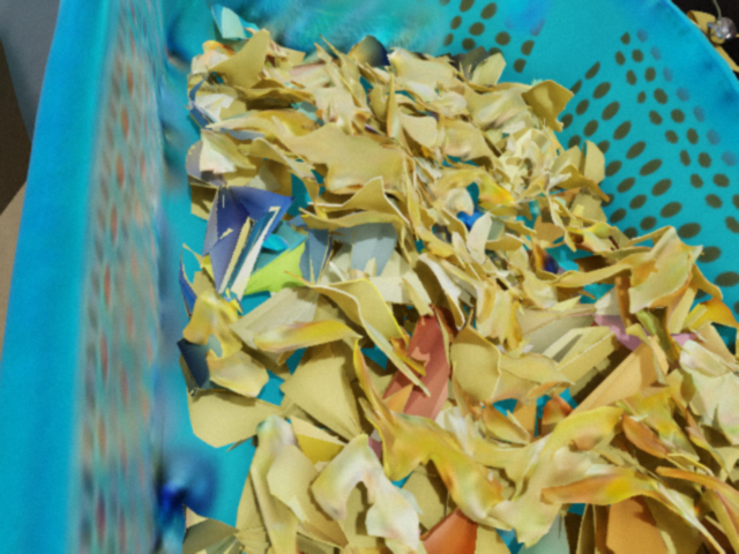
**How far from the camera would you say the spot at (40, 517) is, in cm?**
6.2 cm

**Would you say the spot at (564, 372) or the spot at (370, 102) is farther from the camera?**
The spot at (370, 102)

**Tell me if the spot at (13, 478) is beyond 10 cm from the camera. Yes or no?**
No

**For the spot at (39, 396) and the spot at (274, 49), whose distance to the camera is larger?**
The spot at (274, 49)

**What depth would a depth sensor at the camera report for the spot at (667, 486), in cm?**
13.2 cm

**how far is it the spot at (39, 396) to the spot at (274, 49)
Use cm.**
16.6 cm

